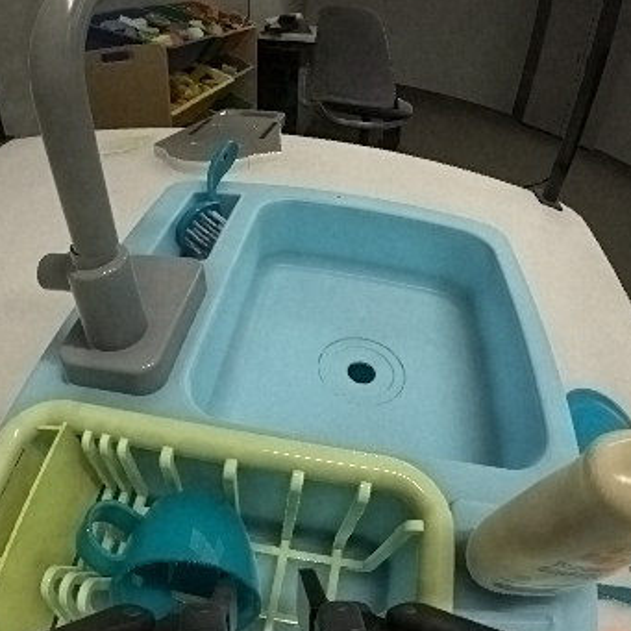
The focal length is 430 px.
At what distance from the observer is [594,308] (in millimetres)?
451

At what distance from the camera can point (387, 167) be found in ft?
2.10

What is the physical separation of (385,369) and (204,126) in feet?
1.87

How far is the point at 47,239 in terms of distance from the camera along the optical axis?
432 millimetres

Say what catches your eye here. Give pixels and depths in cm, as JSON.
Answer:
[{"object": "blue toy brush", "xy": [198, 215], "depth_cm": 28.1}, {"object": "blue toy mug", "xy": [191, 520], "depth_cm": 13.6}, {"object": "chair", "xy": [356, 58], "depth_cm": 163.5}, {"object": "yellow-green dish rack", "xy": [15, 537], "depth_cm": 10.8}, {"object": "grey toy faucet", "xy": [113, 328], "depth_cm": 16.0}]

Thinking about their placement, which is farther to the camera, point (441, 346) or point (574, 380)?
point (574, 380)

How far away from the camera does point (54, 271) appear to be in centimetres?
15.0

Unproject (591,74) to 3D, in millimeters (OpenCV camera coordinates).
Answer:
(415, -384, 502)

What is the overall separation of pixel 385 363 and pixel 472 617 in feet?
0.61

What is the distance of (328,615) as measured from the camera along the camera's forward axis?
0.297 feet

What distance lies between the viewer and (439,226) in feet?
1.03

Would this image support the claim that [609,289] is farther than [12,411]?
Yes

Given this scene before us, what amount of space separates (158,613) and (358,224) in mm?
282

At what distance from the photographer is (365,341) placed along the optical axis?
298mm

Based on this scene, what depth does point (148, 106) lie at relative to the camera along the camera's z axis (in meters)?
1.02

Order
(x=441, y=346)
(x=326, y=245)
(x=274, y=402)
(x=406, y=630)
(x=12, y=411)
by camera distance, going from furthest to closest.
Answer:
(x=326, y=245) → (x=441, y=346) → (x=274, y=402) → (x=12, y=411) → (x=406, y=630)

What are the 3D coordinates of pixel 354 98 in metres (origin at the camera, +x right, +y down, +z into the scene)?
(0.192, -0.968, 1.773)

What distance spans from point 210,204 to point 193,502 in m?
0.20
